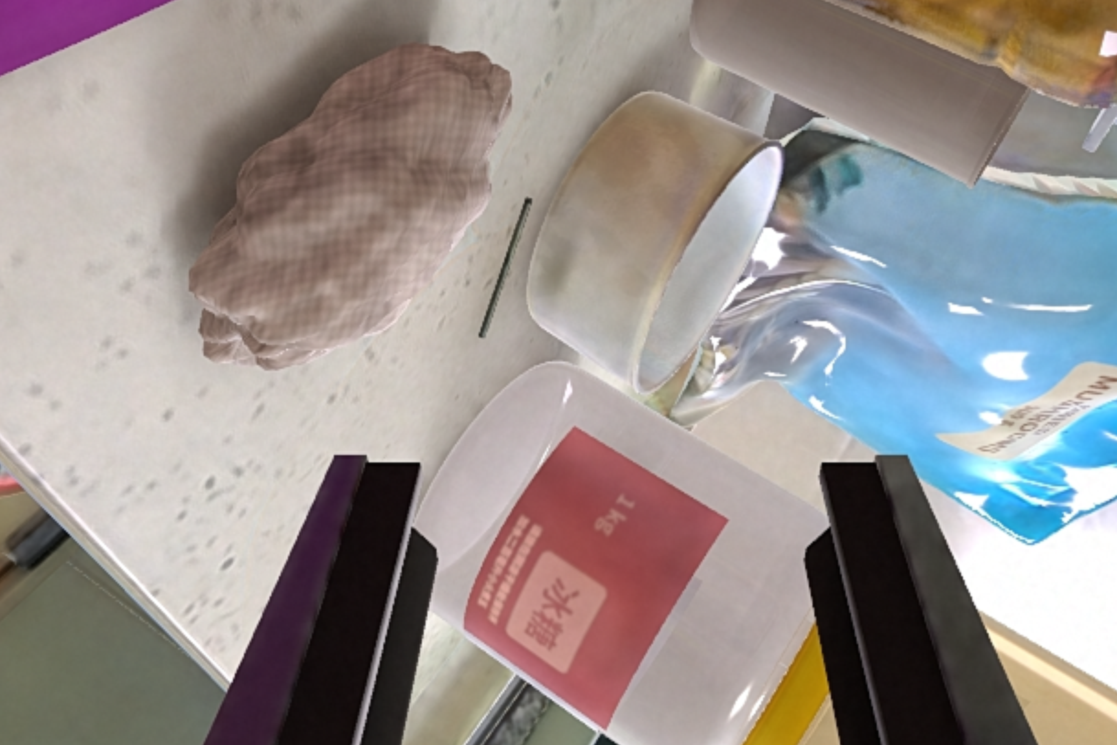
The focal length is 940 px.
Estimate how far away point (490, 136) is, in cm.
23.2
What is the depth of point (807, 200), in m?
0.445
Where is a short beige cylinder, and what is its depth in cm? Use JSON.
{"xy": [653, 177], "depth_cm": 35.5}
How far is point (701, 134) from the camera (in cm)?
36.6
